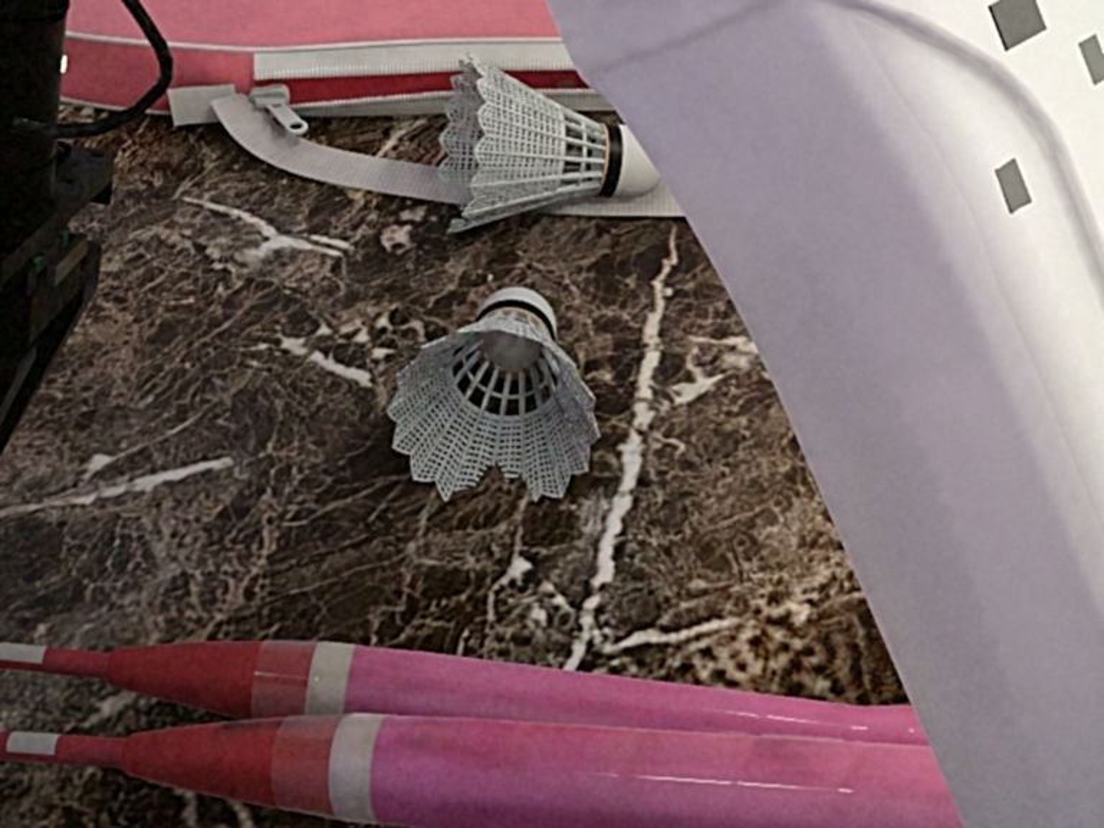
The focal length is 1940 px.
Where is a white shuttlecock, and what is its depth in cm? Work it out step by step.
Location: (522, 315)
Endpoints: (409, 454), (577, 370)
Apparent size = √((577 − 409)² + (454 − 370)²) = 188 px
True size ≈ 5.9 cm
Depth = focal length × true size ÷ apparent size = 1940 × 5.9 ÷ 188 = 60.9 cm
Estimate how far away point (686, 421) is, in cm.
61.8
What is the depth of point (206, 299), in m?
0.667
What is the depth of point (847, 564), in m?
0.570
